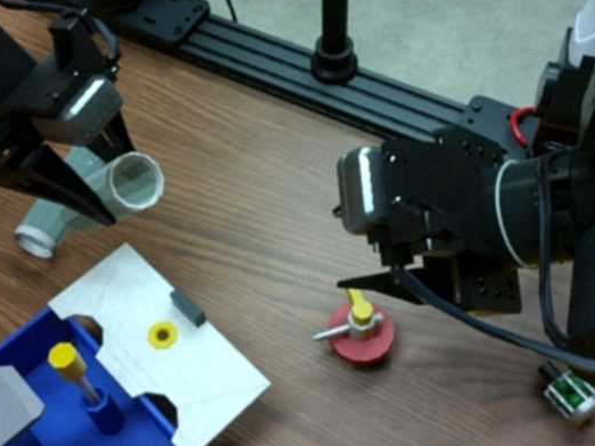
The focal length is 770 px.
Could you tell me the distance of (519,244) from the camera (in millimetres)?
398

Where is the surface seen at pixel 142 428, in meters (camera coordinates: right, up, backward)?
(-0.120, -0.159, -0.597)

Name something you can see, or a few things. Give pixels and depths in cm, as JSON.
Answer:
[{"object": "open tube", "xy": [149, 188], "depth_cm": 54.1}, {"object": "yellow-knobbed rod", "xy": [66, 356], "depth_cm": 49.9}, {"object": "stopper", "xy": [370, 324], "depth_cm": 59.2}]

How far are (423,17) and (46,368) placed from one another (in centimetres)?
151.1

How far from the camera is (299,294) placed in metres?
0.663

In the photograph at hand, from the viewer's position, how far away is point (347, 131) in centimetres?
76.0

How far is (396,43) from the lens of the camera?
6.091 feet

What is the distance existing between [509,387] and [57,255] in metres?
0.404

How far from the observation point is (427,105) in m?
0.749

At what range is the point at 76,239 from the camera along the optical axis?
2.303 feet

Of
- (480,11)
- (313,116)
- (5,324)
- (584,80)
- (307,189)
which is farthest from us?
(480,11)

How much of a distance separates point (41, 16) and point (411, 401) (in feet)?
1.951

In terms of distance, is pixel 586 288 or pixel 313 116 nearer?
pixel 586 288

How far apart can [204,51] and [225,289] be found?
0.279m

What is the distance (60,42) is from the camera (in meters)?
0.448

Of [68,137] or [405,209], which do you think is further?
[68,137]

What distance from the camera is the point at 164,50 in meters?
0.823

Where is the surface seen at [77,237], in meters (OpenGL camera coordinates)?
(-0.201, -0.013, -0.703)
